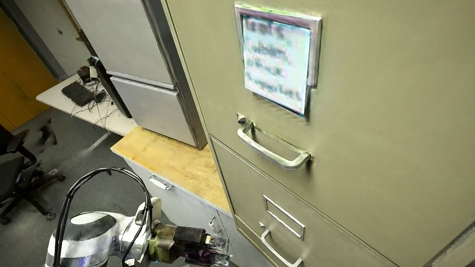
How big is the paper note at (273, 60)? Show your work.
Actual span ≈ 7.4 cm
Edges: (270, 101), (277, 22)
Apparent span = √((277 − 270)² + (101 − 22)²) = 79 px
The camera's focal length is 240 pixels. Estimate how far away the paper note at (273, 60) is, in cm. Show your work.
Depth = focal length × actual span ÷ apparent span = 240 × 7.4 ÷ 79 = 22.5 cm
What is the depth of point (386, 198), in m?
0.21
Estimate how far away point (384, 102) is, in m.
0.16
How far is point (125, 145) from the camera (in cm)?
115.1
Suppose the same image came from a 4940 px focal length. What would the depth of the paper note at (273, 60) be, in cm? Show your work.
Depth = focal length × actual span ÷ apparent span = 4940 × 7.4 ÷ 79 = 462.7 cm
